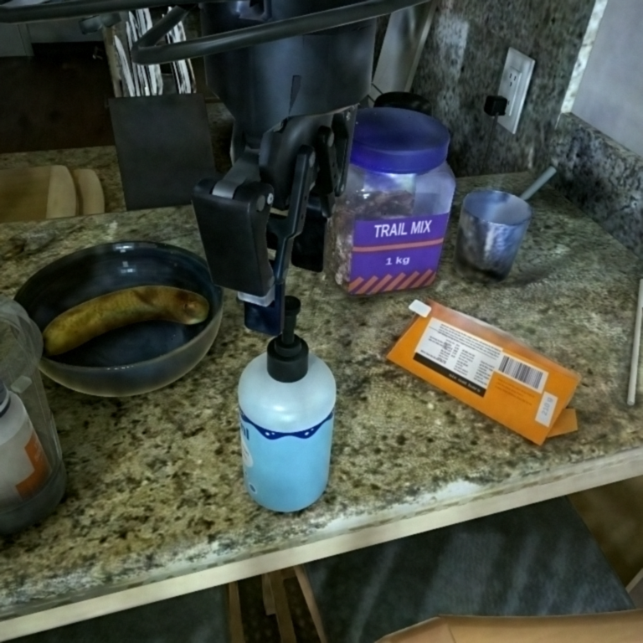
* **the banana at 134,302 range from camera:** 559 millimetres
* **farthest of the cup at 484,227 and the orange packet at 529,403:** the cup
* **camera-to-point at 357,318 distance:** 619 millimetres
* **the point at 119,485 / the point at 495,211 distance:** 507 millimetres
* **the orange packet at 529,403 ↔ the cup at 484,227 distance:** 208 millimetres
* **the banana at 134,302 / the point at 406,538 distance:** 486 millimetres
